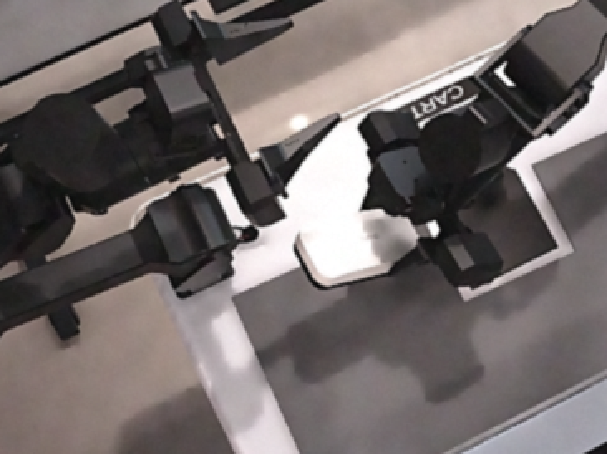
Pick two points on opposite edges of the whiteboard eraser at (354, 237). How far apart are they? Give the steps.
Physical size ≈ 6.5 cm
Opposite edges: (349, 213), (364, 281)
Size in pixels = sqrt((364 - 349)^2 + (281 - 213)^2) = 70 px
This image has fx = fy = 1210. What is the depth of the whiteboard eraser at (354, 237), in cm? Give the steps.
Distance from the camera = focal length * physical size / size in pixels = 1210 * 6.5 / 70 = 112.4 cm
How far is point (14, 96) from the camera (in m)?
2.10
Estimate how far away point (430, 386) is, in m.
1.27
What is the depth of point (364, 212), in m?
1.14
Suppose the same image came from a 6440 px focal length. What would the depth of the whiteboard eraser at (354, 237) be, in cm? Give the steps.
Distance from the camera = focal length * physical size / size in pixels = 6440 * 6.5 / 70 = 598.0 cm
